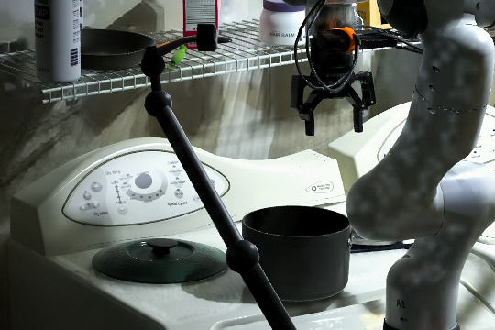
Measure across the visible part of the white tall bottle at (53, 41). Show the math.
Actual span ≈ 7.9 cm
Opposite edges: (35, 42), (79, 41)
Apparent span = √((79 - 35)² + (42 - 41)²) = 44 px
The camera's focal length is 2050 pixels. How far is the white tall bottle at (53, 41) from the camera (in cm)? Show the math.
Depth = focal length × actual span / apparent span = 2050 × 7.9 / 44 = 368.1 cm
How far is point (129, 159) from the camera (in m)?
3.805
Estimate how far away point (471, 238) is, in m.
3.106
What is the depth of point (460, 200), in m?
3.078
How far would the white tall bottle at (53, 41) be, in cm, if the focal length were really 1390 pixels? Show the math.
Depth = focal length × actual span / apparent span = 1390 × 7.9 / 44 = 249.6 cm
